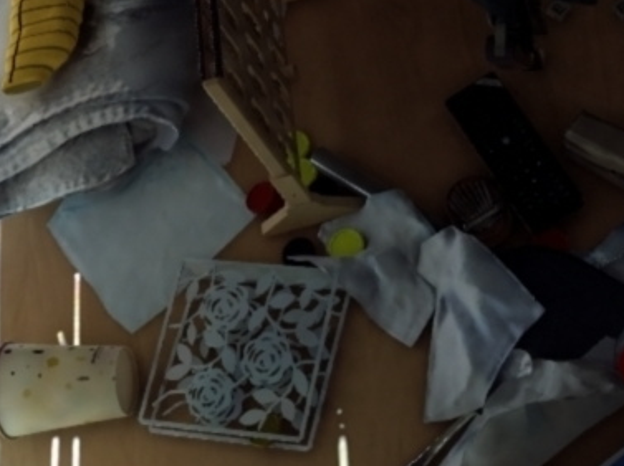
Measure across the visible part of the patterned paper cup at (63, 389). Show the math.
Real size ≈ 7.1 cm
Opposite edges: (63, 345), (63, 427)
Size in pixels = 427 − 345 = 82 px
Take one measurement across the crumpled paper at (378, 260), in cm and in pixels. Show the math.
Real size ≈ 9.6 cm
Opposite edges: (352, 297), (417, 209)
Size in pixels = √((417 − 352)² + (297 − 209)²) = 109 px
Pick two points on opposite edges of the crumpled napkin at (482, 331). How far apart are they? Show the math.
Real size ≈ 13.0 cm
Opposite edges: (478, 241), (485, 398)
Size in pixels = √((485 − 478)² + (398 − 241)²) = 157 px
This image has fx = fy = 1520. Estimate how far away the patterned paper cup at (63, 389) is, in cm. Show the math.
Distance = focal length × real size ÷ size in pixels = 1520 × 7.1 ÷ 82 = 131.6 cm
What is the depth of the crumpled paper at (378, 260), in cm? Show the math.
Distance = focal length × real size ÷ size in pixels = 1520 × 9.6 ÷ 109 = 133.9 cm
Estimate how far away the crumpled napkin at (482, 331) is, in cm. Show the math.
Distance = focal length × real size ÷ size in pixels = 1520 × 13.0 ÷ 157 = 125.9 cm
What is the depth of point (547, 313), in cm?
126.3
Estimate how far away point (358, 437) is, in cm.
127.7
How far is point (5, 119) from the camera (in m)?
1.45
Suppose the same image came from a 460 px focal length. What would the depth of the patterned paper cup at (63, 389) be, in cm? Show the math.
Distance = focal length × real size ÷ size in pixels = 460 × 7.1 ÷ 82 = 39.8 cm
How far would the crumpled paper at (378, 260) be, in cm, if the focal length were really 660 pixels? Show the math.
Distance = focal length × real size ÷ size in pixels = 660 × 9.6 ÷ 109 = 58.1 cm
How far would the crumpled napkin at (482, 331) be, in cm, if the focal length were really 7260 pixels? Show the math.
Distance = focal length × real size ÷ size in pixels = 7260 × 13.0 ÷ 157 = 601.1 cm
